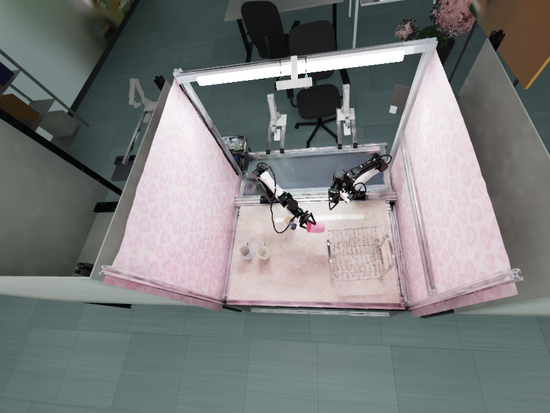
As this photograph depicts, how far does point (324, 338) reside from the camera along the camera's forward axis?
215.6cm

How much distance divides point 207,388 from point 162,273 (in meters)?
1.597

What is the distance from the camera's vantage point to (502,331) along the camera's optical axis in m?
1.898

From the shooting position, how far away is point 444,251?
3.440ft

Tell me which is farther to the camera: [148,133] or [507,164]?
[148,133]

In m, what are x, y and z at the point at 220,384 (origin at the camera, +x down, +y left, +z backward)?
(1.519, 0.457, -2.175)

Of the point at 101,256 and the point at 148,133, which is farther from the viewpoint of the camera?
the point at 148,133

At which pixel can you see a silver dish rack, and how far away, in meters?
[379, 244], 1.516 meters

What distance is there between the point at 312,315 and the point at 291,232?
3.020ft

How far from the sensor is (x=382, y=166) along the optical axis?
5.239ft

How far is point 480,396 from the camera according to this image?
5.786ft

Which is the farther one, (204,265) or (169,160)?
(204,265)

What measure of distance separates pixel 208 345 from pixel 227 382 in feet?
1.157

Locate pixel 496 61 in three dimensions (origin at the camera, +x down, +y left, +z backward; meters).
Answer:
(-0.608, -0.933, -1.009)

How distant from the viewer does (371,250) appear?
1.662 meters

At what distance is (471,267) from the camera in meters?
0.842

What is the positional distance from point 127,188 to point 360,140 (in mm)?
2625

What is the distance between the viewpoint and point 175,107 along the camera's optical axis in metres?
1.370
